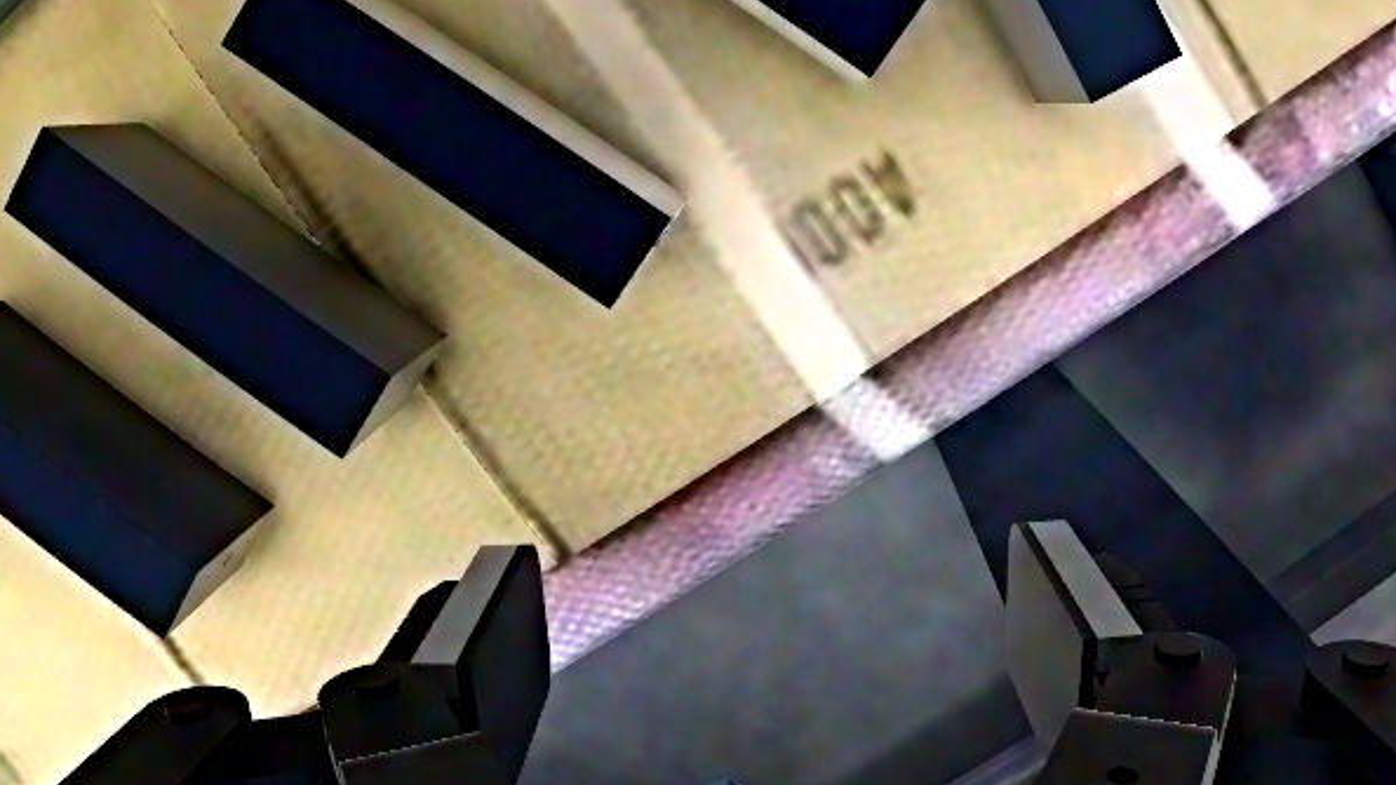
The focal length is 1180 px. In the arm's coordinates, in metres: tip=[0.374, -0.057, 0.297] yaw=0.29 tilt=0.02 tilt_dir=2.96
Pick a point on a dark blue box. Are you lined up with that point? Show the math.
Dark blue box: pixel (471, 151)
Spot straight below the gripper: (779, 275)
Gap right in the image ≈ -0.091 m
Gap up in the image ≈ 0.054 m
Image right, in the arm's axes = (cos(yaw), sin(yaw)) = (cos(0.29), sin(0.29)) = (0.958, 0.286)
Image up, in the arm's axes = (-sin(yaw), cos(yaw)) = (-0.286, 0.958)
Move = gap right * image right + gap up * image up = -0.091 * (0.958, 0.286) + 0.054 * (-0.286, 0.958) = (-0.103, 0.026) m
Target = tip + move = (0.374, -0.057) + (-0.103, 0.026) = (0.271, -0.031) m
Distance to move = sqrt((-0.103)^2 + 0.026^2) = 0.106 m
Lined up (within 0.02 m)? 0.106 >= 0.02, so no
